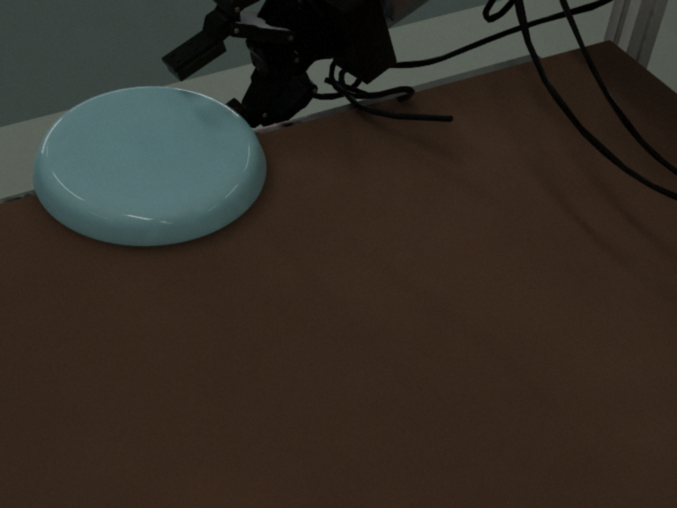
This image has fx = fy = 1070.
From where the picture was taken, the light blue plate at (200, 174) is about 82.0 centimeters away.
A string stretched from the light blue plate at (200, 174) to point (433, 9) would measure 176.0 centimeters.
In camera coordinates, point (290, 60) has a depth of 91.9 centimeters.
